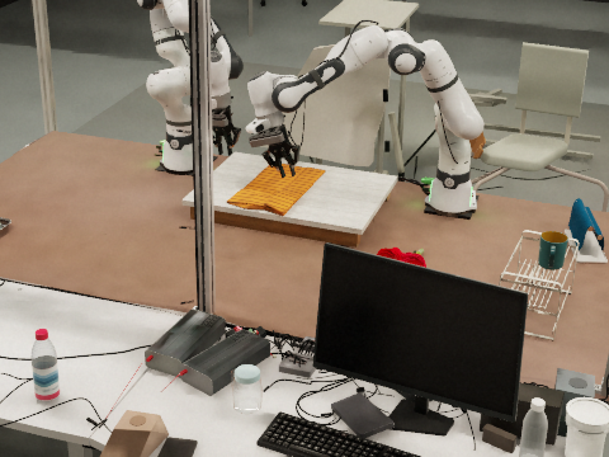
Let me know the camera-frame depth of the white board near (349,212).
Roughly 11.6 feet.
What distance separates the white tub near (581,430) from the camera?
Close to 7.9 feet.
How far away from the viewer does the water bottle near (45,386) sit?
Roughly 8.7 feet from the viewpoint.
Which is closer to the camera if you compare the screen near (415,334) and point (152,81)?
Going with the screen near (415,334).
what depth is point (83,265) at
It's roughly 10.9 feet from the lens.
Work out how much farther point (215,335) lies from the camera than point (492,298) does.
That's about 1.9 feet.
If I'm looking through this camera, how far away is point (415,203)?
It's roughly 12.4 feet from the lens.
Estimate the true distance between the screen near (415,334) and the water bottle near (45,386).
Best guess: 3.1 feet.
